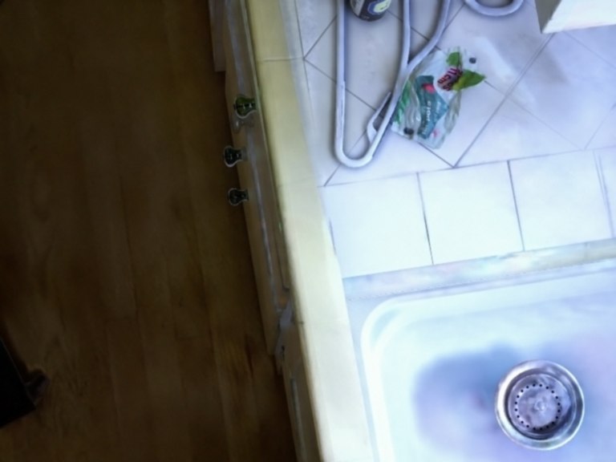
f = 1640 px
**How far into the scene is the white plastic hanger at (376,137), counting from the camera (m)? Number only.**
1.89

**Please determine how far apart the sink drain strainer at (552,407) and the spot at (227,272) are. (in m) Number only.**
0.85

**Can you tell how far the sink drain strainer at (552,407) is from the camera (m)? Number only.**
2.05

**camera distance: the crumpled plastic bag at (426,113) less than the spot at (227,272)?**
yes

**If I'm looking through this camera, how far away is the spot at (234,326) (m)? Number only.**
2.74

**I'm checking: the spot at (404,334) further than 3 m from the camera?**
no

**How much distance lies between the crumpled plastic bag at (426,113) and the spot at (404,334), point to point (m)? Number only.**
0.29

